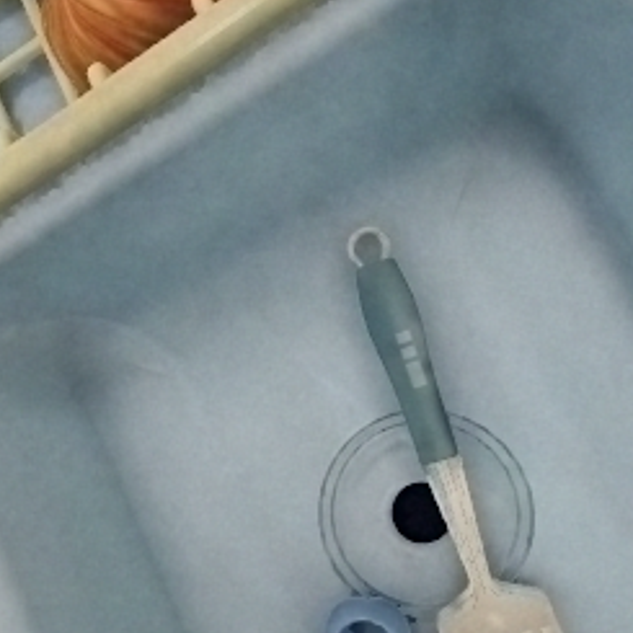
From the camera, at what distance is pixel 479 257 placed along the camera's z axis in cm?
16.4

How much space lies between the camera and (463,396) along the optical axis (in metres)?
0.158

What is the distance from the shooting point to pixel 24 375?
0.501ft

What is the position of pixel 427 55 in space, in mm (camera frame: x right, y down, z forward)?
(25, -57, 135)

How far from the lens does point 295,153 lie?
143 millimetres

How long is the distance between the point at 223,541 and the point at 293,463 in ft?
0.111

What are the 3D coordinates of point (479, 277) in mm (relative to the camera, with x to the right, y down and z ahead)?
(47, -9, 163)

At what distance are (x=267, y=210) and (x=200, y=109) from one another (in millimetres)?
42

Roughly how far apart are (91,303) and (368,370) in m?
0.083

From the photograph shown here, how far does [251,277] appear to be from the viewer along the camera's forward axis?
0.558 ft

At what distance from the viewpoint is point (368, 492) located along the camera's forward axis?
0.162 metres

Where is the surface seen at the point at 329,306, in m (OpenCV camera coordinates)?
(0.004, -0.001, 0.170)

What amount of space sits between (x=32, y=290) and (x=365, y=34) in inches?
3.90

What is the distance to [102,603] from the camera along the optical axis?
0.438 ft

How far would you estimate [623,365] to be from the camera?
0.495 feet

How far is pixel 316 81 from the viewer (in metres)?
0.125
